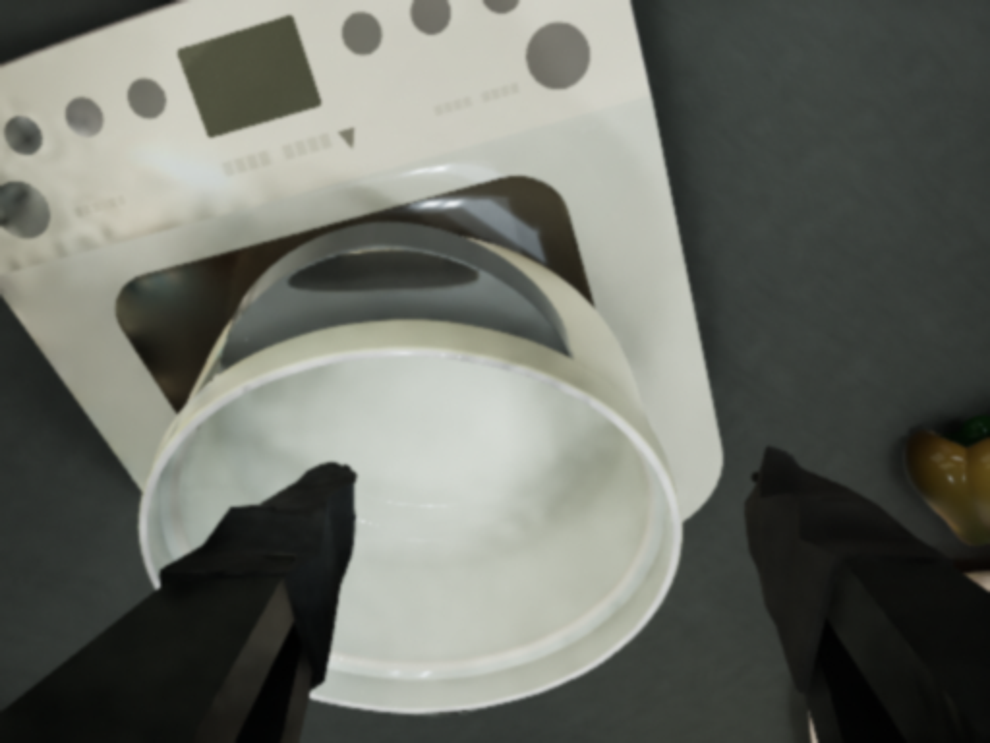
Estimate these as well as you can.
Left or right: where is the spot at (126, 281) relative to the jaws? Use a full sentence.
Answer:
To center on the spot at (126, 281), the arm must translate left.
How far does the spot at (16, 18) lie from the point of view of this shot? (in cm) Use a full sentence.
Answer:
Relative to the camera, the spot at (16, 18) sits at a depth of 23.2 cm.
What is the distance that the fingertips are from the spot at (20, 658)? (in cm) Use a full sentence.
Answer:
From the fingertips, the distance to the spot at (20, 658) comes to 32.2 cm.
Relative to where the hand is now, is the spot at (16, 18) left or right? Use a full sentence.
Answer:
With the gripper as reference, the spot at (16, 18) sits to the left.
